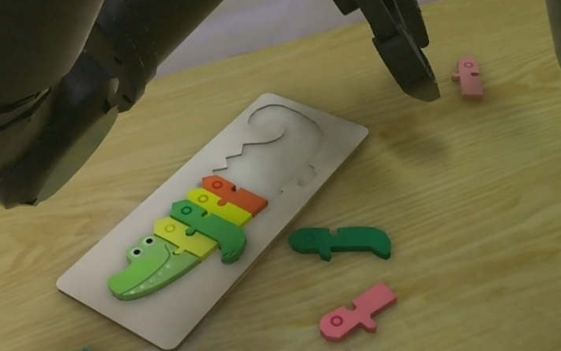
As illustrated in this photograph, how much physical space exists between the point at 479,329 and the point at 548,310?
0.058 meters

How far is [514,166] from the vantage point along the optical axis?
68.3 cm

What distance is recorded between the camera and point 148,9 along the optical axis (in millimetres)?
390

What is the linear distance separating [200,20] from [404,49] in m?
0.236

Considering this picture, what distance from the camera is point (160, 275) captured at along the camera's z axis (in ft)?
1.996

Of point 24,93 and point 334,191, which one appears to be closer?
point 24,93

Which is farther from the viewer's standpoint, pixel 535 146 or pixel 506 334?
pixel 535 146

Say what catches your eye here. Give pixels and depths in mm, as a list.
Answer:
- wooden crocodile puzzle board [287, 165]: 704 mm

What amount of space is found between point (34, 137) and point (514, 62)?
623 mm

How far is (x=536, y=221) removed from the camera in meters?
0.633

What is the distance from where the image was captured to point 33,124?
277 millimetres

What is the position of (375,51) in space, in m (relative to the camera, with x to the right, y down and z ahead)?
(0.106, -0.137, 0.832)

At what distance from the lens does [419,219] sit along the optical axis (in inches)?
25.42

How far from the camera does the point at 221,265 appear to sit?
2.031ft

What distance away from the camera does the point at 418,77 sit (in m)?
0.632

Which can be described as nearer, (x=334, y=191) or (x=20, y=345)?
(x=20, y=345)

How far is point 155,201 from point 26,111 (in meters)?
0.418

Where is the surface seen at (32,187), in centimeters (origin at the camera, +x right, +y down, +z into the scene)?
(-10.2, 0.5, 31.3)
